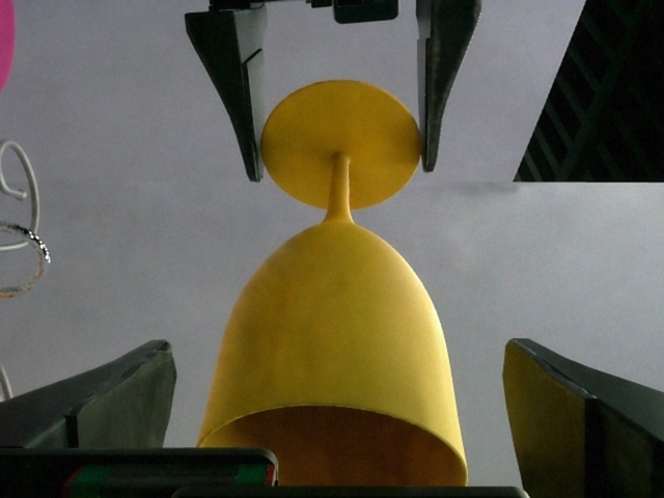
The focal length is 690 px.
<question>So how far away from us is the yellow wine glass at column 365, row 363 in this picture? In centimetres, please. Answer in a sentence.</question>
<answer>The estimated depth of the yellow wine glass at column 365, row 363 from the camera is 19 centimetres.</answer>
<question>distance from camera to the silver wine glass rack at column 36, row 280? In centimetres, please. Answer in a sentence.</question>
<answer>Looking through the camera, the silver wine glass rack at column 36, row 280 is about 27 centimetres away.</answer>
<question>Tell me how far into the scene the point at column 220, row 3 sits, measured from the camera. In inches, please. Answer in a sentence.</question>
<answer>The depth of the point at column 220, row 3 is 14 inches.</answer>
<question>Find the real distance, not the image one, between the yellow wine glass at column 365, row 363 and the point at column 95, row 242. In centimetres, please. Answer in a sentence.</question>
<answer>From the yellow wine glass at column 365, row 363 to the point at column 95, row 242 it is 77 centimetres.</answer>
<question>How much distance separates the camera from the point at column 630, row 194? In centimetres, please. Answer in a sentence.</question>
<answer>From the lens, the point at column 630, row 194 is about 113 centimetres away.</answer>
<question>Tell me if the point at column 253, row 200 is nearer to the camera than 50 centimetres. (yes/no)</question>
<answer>No</answer>
